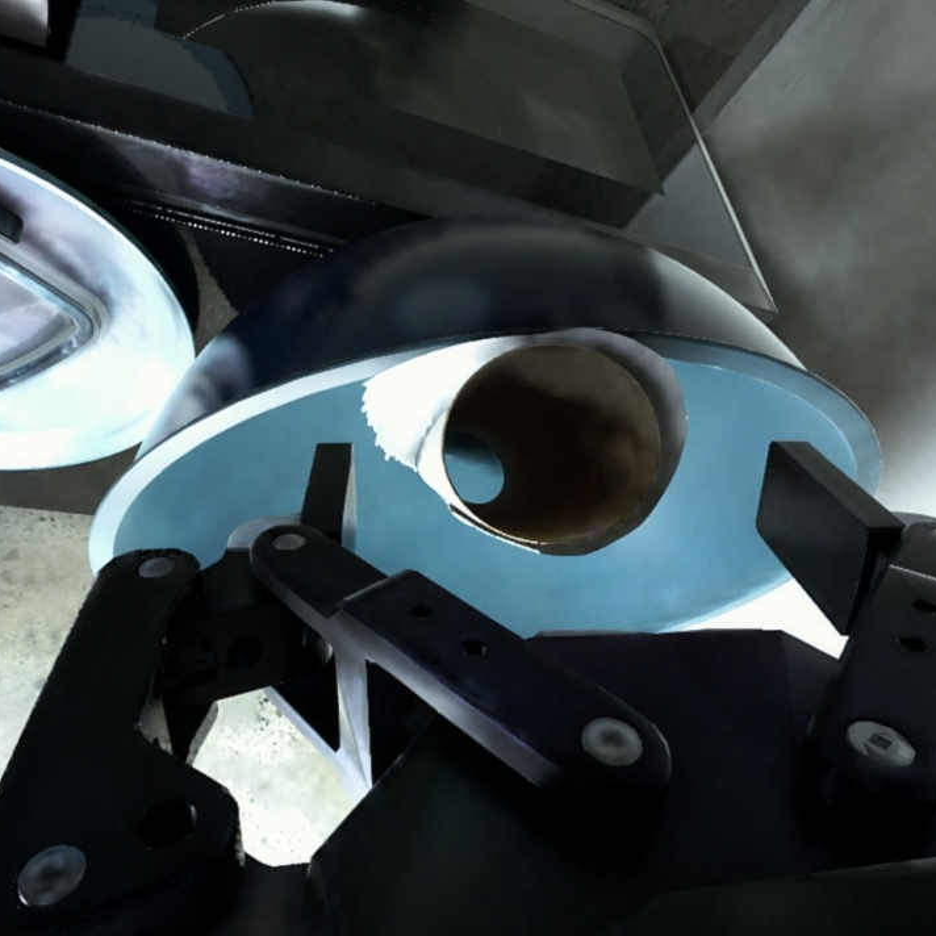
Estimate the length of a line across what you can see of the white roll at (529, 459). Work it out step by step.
Physical size ≈ 5.0 cm
Edges: (515, 335), (541, 553)
Apparent size = √((541 - 515)² + (553 - 335)²) = 220 px
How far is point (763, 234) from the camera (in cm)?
44.7
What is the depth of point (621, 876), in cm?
6.7
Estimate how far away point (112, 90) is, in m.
0.276
